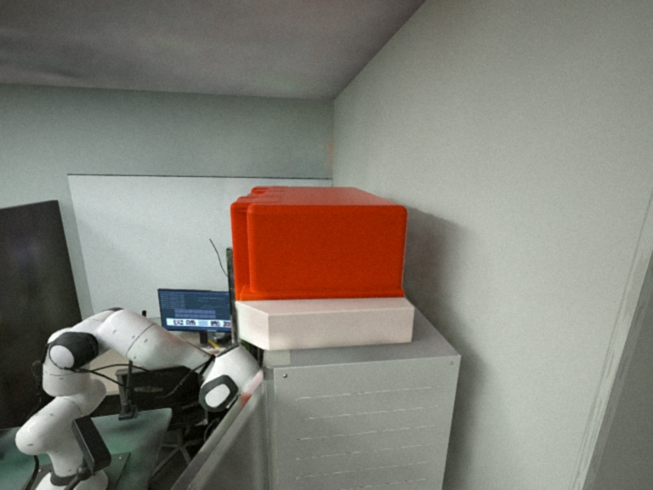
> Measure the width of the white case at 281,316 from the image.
0.11m
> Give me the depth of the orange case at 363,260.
0.78m
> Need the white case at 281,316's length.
0.44m
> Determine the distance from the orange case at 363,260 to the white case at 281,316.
0.25m
